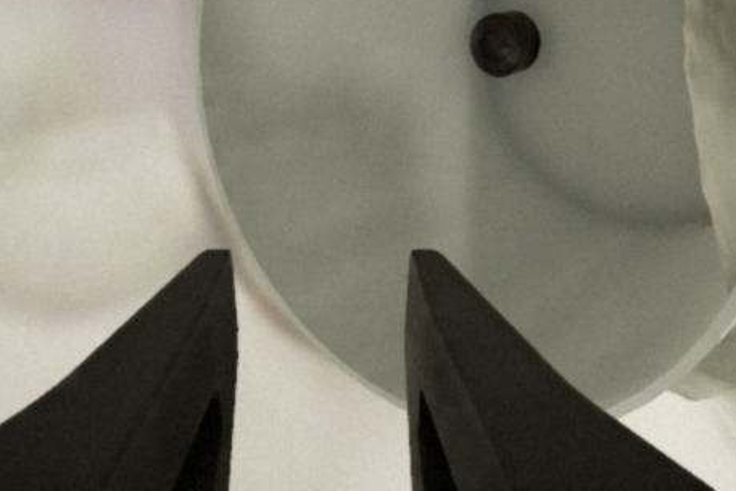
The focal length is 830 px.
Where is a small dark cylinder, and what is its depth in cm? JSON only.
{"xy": [514, 52], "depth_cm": 21.2}
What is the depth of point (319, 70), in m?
0.193
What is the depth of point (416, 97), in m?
0.214
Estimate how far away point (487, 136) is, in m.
0.227
